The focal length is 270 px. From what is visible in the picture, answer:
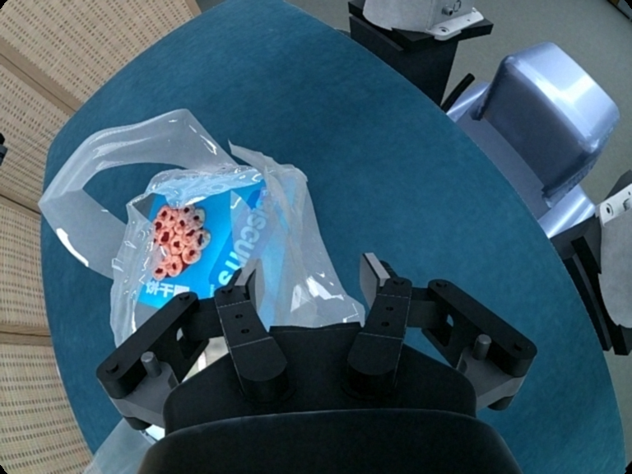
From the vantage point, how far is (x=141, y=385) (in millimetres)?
62

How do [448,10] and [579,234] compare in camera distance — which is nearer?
[579,234]

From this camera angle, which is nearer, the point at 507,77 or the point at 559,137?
the point at 559,137

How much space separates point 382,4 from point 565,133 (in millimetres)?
323

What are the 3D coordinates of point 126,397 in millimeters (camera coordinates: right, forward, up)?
(-56, 56, -48)

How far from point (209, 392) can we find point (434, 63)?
521mm

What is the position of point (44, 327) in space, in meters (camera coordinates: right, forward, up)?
(-0.804, 0.467, -0.267)

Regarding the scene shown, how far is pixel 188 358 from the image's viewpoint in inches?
3.64

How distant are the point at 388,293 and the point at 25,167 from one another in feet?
3.897

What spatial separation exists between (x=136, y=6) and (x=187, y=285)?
118.4 centimetres

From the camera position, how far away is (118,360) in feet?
0.201

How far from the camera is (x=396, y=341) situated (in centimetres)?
6.3

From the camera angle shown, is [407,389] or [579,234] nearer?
[407,389]

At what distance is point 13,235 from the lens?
18.59 inches

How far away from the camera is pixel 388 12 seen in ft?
0.941

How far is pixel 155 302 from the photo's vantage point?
0.212 meters

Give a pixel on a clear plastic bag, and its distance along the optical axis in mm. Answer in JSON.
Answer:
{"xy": [279, 236], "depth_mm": 146}

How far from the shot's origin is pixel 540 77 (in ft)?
0.788
